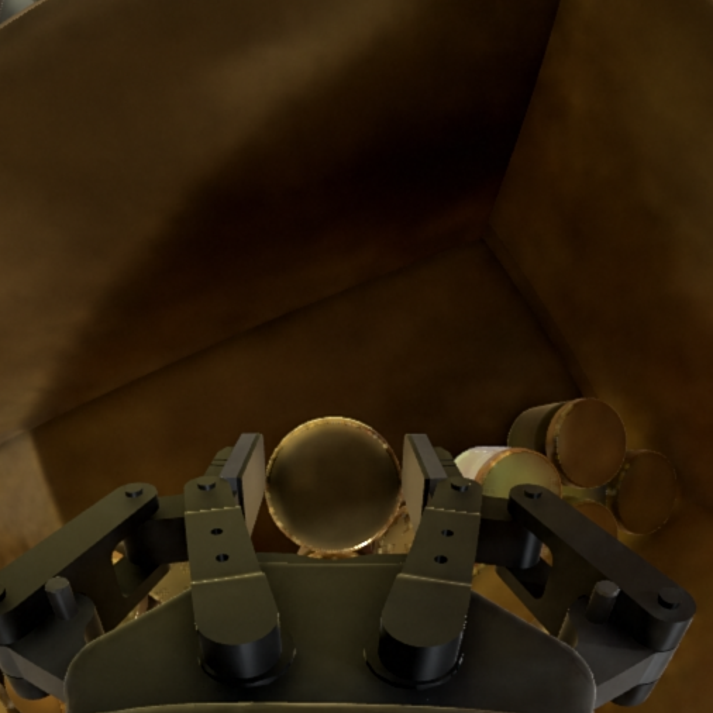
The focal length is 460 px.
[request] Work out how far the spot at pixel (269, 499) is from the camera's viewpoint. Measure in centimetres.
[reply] Estimated at 15.5 centimetres.
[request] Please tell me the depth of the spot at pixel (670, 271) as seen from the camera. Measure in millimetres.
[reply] Depth: 170 millimetres.
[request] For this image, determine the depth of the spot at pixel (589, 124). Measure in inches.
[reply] Depth: 6.7 inches.
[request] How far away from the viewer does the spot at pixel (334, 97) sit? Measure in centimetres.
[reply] Looks like 14.9 centimetres.
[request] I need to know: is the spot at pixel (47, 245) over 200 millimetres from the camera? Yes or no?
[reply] no
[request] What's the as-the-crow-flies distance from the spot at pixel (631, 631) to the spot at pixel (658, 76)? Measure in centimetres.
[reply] Around 17.2 centimetres.
